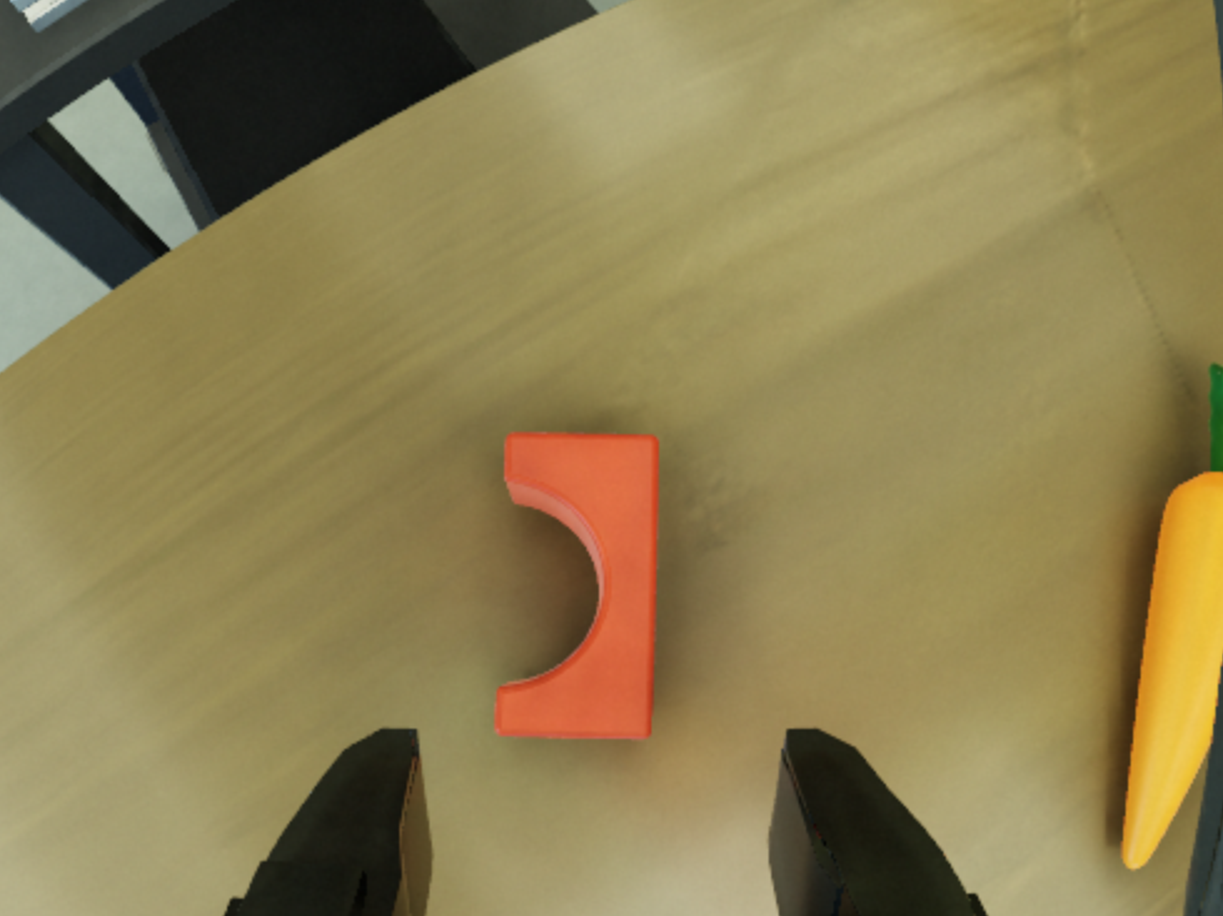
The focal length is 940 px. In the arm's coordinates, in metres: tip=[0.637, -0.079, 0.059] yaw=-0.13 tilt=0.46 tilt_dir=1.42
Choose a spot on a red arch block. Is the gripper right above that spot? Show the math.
Red arch block: pixel (622, 482)
Going straight down, the gripper lands at: (592, 754)
Gap right in the picture ~ 0.005 m
Gap up in the picture ~ 0.055 m
Picture right, in the arm's axes = (cos(yaw), sin(yaw)) = (cos(-0.13), sin(-0.13)) = (0.992, -0.130)
Picture up, in the arm's axes = (-sin(yaw), cos(yaw)) = (0.130, 0.992)
Move = gap right * picture right + gap up * picture up = 0.005 * (0.992, -0.130) + 0.055 * (0.130, 0.992) = (0.012, 0.054) m
Goal = tip + move = (0.637, -0.079) + (0.012, 0.054) = (0.649, -0.025) m
Distance to move = sqrt(0.012**2 + 0.054**2) = 0.055 m
Lined up (within 0.02 m)? 0.055 >= 0.02, so no
